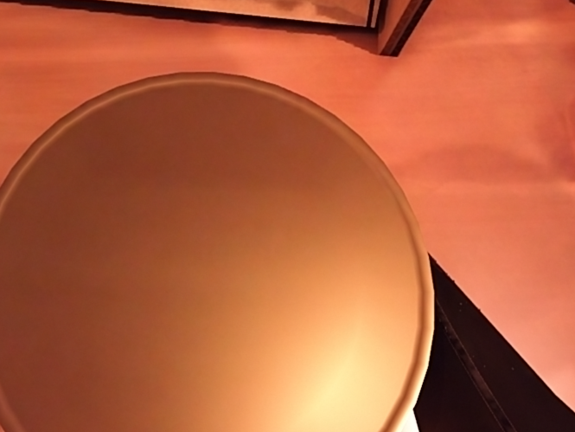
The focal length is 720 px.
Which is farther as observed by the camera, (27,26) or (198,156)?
(27,26)

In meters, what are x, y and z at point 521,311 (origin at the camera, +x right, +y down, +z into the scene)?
(0.067, 0.027, 0.220)

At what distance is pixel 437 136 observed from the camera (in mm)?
229

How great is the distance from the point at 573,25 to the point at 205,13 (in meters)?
0.121

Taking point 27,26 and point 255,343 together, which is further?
point 27,26

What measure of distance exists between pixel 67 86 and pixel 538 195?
14.9 centimetres

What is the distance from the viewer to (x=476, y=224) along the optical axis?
0.737ft

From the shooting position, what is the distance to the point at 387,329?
108mm

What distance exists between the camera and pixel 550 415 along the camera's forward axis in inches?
3.95

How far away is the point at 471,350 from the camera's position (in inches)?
4.25

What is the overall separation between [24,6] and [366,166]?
0.157 metres

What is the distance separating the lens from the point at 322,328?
4.20 inches

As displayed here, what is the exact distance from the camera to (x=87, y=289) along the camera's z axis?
103mm

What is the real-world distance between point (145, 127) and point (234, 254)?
0.025 m

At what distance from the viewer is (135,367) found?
10.1 cm

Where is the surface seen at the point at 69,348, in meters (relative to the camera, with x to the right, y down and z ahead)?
(-0.031, 0.019, 0.101)
